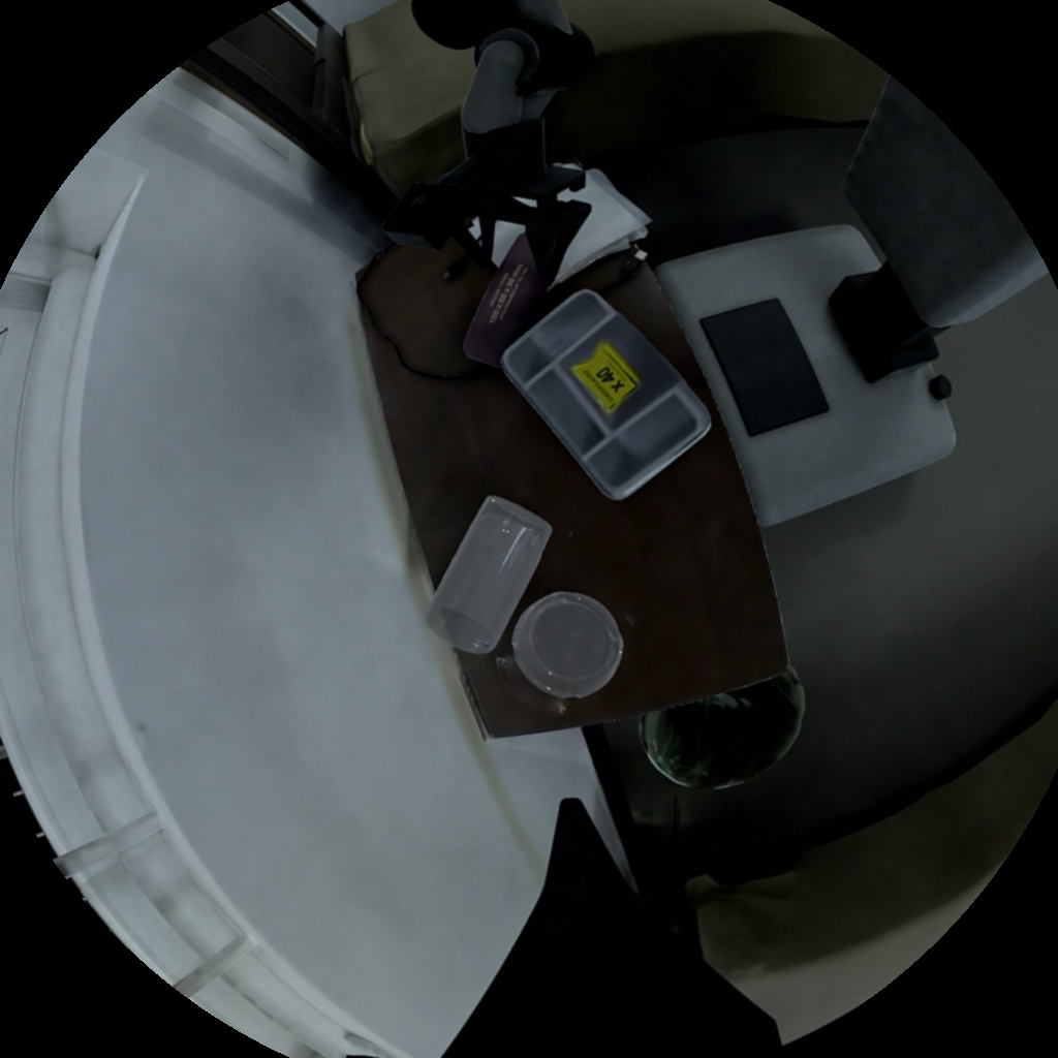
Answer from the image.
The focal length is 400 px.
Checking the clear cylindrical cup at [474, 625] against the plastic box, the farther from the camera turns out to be the clear cylindrical cup.
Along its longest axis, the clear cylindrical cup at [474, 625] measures five inches.
